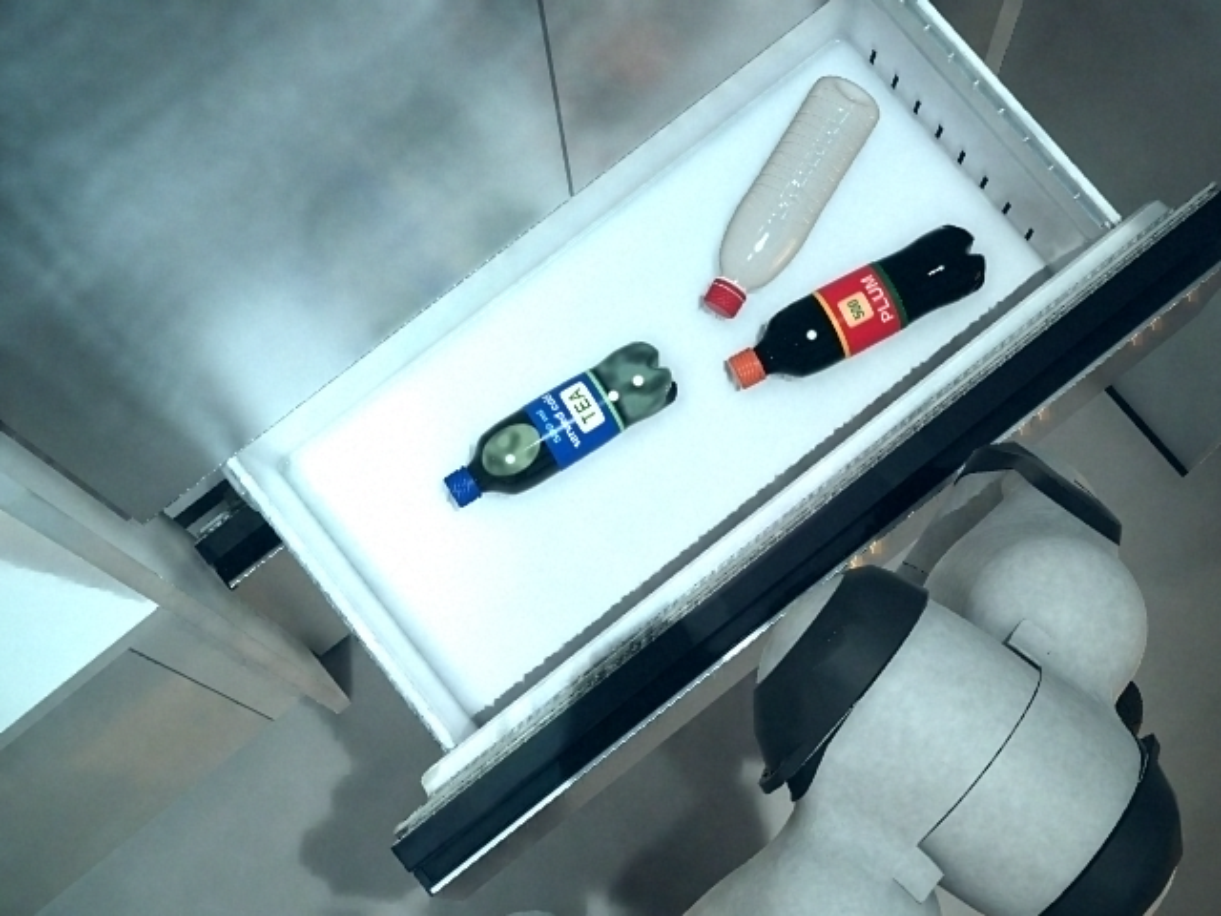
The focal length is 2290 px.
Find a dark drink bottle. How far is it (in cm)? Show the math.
Position in the image: (945, 275)
Endpoints: (759, 362), (971, 251)
Size in the image = √((971 − 759)² + (362 − 251)²) = 239 px
True size ≈ 19.7 cm
Depth = focal length × true size / size in the image = 2290 × 19.7 / 239 = 188.8 cm
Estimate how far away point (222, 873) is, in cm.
246.6
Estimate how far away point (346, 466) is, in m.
1.943
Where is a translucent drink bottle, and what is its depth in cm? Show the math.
Position in the image: (804, 170)
Endpoints: (732, 285), (858, 84)
Size in the image = √((858 − 732)² + (285 − 84)²) = 237 px
True size ≈ 20.1 cm
Depth = focal length × true size / size in the image = 2290 × 20.1 / 237 = 194.2 cm
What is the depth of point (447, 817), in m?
1.658
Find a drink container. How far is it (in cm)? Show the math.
Position in the image: (538, 447)
Endpoints: (473, 480), (661, 366)
Size in the image = √((661 − 473)² + (480 − 366)²) = 220 px
True size ≈ 18.1 cm
Depth = focal length × true size / size in the image = 2290 × 18.1 / 220 = 188.4 cm
